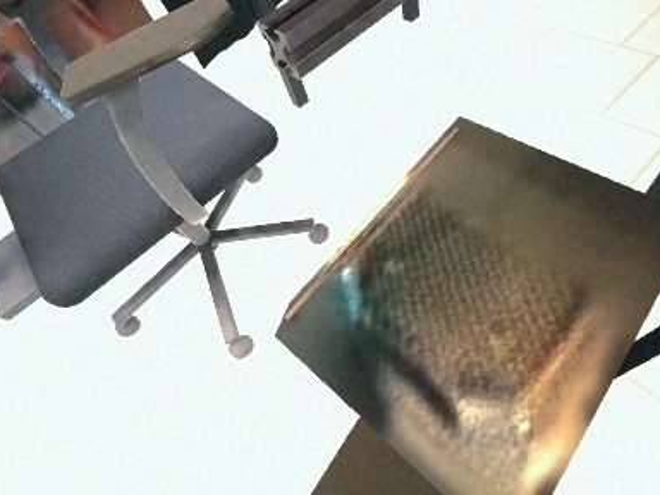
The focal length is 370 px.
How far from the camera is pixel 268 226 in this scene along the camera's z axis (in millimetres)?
999

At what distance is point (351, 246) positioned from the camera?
409mm

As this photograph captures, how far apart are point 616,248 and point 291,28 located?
353mm

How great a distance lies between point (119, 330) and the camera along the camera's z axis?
1.010 m

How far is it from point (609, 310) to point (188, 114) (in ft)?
2.462

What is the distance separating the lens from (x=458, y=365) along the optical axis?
1.052 ft

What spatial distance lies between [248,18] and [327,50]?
1276 mm

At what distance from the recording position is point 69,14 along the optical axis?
112.7 centimetres

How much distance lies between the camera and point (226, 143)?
2.209ft

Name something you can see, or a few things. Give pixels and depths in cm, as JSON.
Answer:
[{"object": "office chair", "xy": [102, 172], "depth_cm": 72.0}, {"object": "brown box", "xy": [530, 291], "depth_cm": 33.7}]

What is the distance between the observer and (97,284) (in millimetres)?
634

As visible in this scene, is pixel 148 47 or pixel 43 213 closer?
pixel 148 47

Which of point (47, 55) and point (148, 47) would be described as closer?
point (148, 47)

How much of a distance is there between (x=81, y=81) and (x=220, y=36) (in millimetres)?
891

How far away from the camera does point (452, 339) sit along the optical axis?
0.333 metres

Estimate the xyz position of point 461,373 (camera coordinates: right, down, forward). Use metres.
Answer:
(0.115, 0.109, 0.316)

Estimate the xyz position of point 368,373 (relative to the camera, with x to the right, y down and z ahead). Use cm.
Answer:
(3.7, 11.6, 34.1)

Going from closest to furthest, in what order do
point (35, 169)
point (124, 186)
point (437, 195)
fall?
point (437, 195) < point (124, 186) < point (35, 169)
